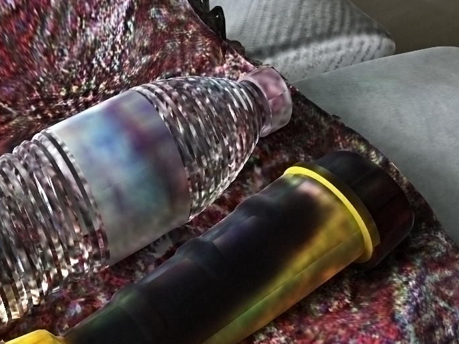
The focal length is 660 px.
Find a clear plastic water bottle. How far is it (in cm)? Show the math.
Location: (72, 168)
Edge pixels: (43, 129), (108, 267)
Apparent size = sqrt((108 - 43)**2 + (267 - 129)**2) = 153 px
Physical size ~ 6.4 cm
Depth = focal length * physical size / apparent size = 660 * 6.4 / 153 = 27.6 cm
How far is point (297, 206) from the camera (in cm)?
26.0
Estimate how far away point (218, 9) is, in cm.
38.6
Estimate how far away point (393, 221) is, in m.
0.263
